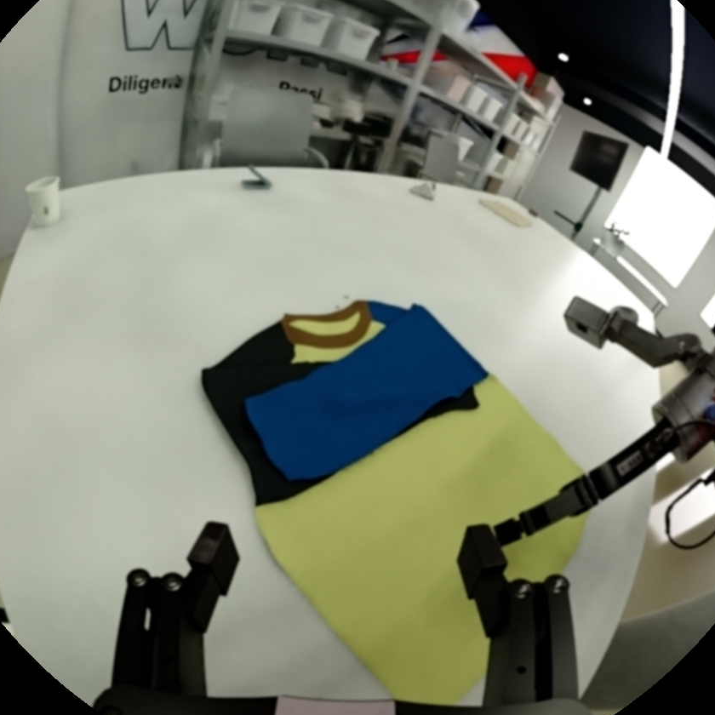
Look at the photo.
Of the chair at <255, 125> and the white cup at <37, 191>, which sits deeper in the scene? chair
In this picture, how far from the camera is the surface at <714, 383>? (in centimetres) 11.9
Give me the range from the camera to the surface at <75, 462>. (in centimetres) 18.9
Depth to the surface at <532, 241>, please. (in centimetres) 112.4
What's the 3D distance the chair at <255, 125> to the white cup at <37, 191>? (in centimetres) 128.0
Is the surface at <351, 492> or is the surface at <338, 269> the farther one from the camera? surface at <338, 269>
